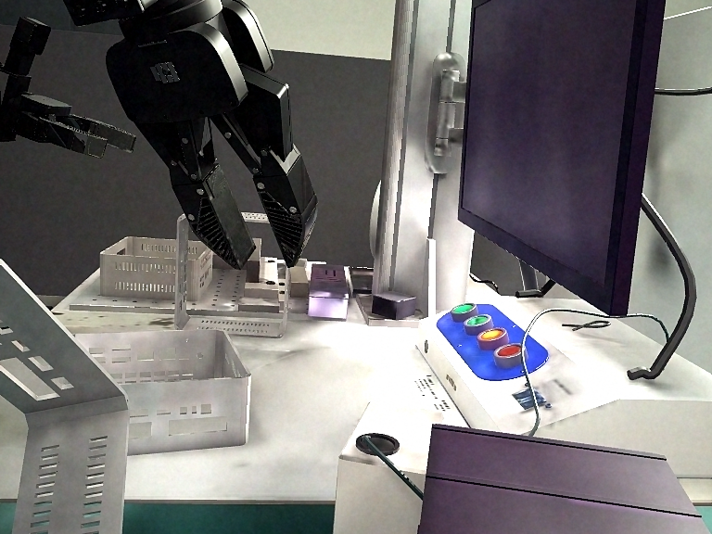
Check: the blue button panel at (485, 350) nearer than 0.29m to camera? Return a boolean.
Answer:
false
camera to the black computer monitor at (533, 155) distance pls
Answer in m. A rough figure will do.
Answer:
approx. 0.63m
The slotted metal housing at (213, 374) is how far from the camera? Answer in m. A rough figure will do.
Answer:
approx. 0.66m
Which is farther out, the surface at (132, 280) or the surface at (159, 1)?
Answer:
the surface at (132, 280)
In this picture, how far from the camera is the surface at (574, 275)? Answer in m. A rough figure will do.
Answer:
approx. 0.53m
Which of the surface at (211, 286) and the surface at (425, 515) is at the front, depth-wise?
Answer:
the surface at (425, 515)
